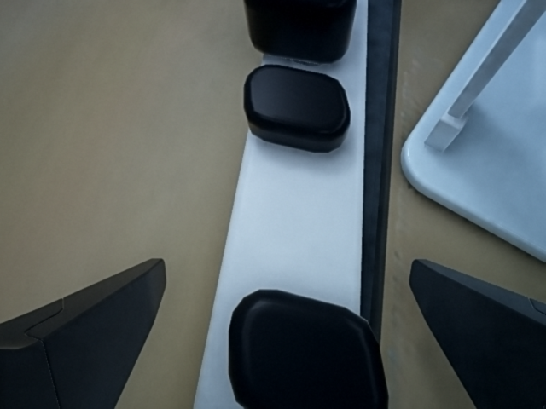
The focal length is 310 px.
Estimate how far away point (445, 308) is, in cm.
8.9
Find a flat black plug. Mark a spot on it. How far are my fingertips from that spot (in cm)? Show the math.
Where the fingertips would meet: pixel (289, 273), depth ≈ 10.9 cm
Flat black plug: pixel (321, 121), depth ≈ 11.5 cm
Ahead = object depth - fingertip depth = 11.5 - 10.9 = 0.6 cm
Right of the fingertips ≈ 1.2 cm
Down from the fingertips ≈ -5.5 cm
Distance = √(ahead² + right² + down²) = √(0.6² + 1.2² + (-5.5)²) = 5.7 cm
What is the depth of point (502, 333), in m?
0.071
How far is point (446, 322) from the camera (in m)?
0.089
